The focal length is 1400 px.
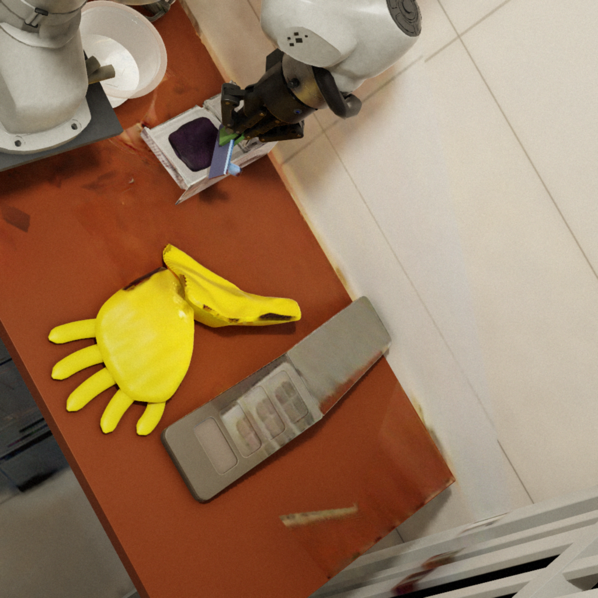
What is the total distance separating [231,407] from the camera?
179.3cm

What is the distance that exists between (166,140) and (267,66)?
22.1 cm

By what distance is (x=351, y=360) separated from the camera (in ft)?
6.287

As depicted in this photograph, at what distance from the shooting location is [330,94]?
163.9 cm

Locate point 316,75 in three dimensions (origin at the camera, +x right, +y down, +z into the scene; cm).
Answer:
(2.1, -26.1, 163.3)

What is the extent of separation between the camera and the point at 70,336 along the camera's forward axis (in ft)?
5.683

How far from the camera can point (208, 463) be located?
1.766m

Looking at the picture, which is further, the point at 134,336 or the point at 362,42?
the point at 134,336

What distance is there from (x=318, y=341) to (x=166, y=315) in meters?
0.223

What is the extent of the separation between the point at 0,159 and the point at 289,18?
1.215 feet

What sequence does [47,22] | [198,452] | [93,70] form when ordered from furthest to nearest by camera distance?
[198,452]
[93,70]
[47,22]

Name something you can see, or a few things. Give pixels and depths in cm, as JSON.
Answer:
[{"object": "blue-grey rectangular plate", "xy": [218, 166], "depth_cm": 181.5}, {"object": "grey bent slab", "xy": [230, 417], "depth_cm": 179.0}, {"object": "folded yellow rubber glove", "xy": [207, 297], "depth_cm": 180.2}, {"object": "translucent plastic tub", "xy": [129, 21], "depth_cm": 187.4}]

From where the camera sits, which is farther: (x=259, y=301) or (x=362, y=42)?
(x=259, y=301)

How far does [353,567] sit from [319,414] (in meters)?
0.479

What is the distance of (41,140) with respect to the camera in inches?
64.27

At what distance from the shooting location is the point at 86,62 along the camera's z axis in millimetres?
1650

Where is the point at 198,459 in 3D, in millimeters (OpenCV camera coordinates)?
(-126, 202, 1763)

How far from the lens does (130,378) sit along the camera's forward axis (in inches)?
68.69
